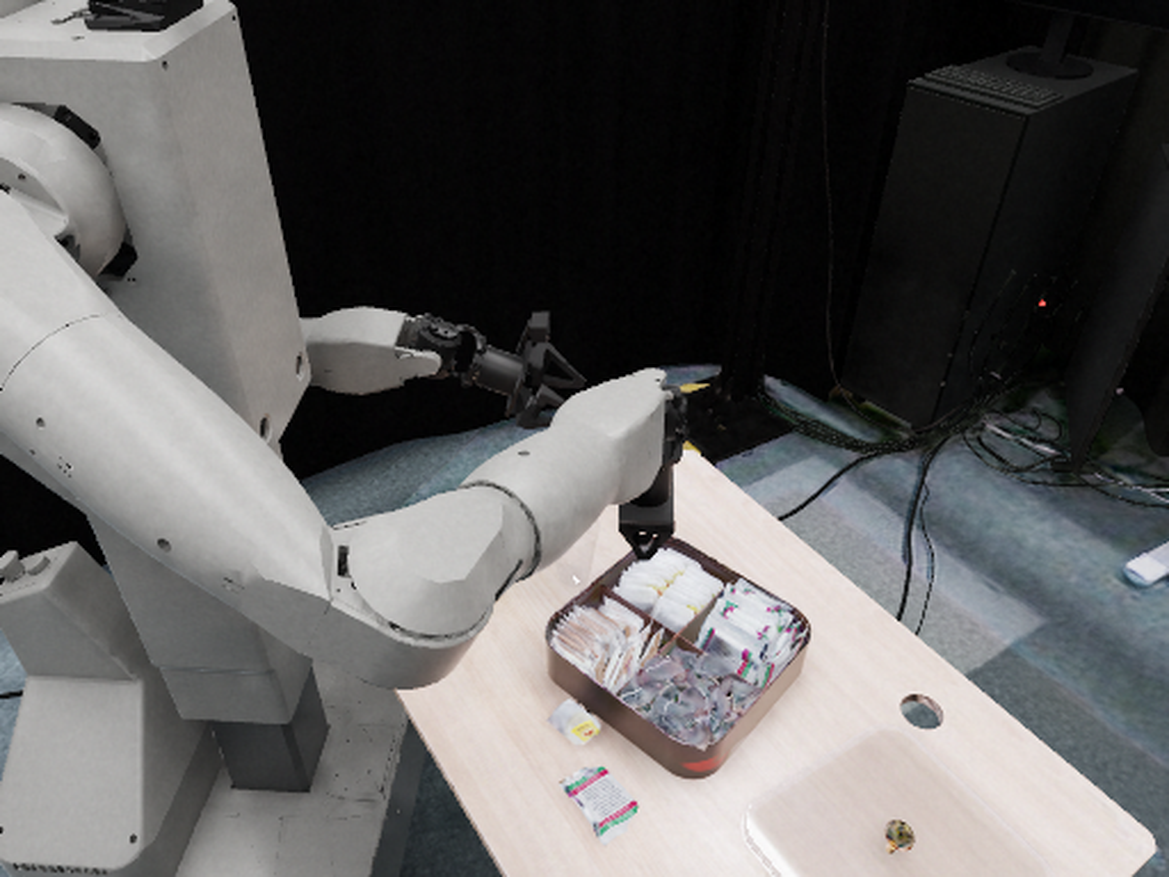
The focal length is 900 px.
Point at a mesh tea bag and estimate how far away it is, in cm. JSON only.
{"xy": [658, 668], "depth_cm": 104.2}
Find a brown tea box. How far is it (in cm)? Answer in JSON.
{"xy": [615, 718], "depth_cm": 103.5}
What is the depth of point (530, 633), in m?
1.163
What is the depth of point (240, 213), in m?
0.860
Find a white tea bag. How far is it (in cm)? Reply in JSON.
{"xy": [581, 722], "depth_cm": 105.1}
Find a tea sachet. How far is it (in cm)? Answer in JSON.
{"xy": [617, 805], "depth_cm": 97.3}
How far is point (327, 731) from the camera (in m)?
1.461
